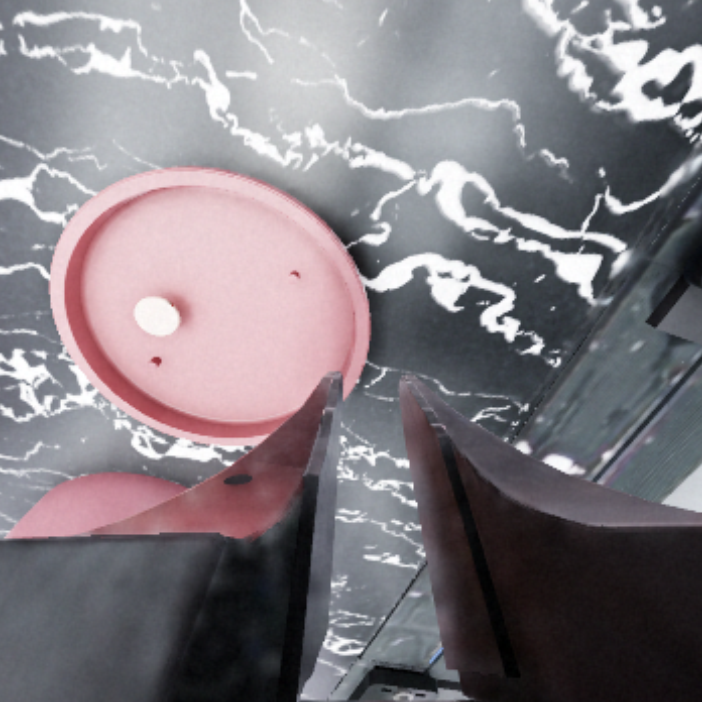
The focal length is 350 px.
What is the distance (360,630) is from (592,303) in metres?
0.332

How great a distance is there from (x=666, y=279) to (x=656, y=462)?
0.426 feet

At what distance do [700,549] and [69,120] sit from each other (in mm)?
199

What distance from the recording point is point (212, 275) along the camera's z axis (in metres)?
0.161

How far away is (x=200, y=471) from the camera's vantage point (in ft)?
0.781

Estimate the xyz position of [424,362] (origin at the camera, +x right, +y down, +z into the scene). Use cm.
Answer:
(3.9, 0.1, 19.2)

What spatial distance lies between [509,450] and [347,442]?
15.7 centimetres

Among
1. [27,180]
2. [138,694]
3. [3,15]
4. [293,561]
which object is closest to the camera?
[138,694]

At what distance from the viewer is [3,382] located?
19.8 cm

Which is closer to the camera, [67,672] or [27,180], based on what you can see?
[67,672]

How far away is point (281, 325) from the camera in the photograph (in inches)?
6.94

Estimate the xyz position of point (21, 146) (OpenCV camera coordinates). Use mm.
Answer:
(-135, -86, 130)

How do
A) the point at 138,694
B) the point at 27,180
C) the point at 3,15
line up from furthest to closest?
the point at 27,180
the point at 3,15
the point at 138,694

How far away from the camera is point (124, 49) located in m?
0.111

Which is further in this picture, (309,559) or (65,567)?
(309,559)

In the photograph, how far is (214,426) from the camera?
208 mm

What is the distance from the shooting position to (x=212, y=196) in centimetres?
14.0

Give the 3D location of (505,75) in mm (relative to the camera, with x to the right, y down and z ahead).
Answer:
(59, -108, 117)

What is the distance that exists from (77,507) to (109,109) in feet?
0.690

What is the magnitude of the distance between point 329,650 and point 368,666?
0.056m

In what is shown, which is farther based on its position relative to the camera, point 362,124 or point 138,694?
point 362,124

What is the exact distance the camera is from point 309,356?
187 mm

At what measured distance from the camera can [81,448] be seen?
227 mm
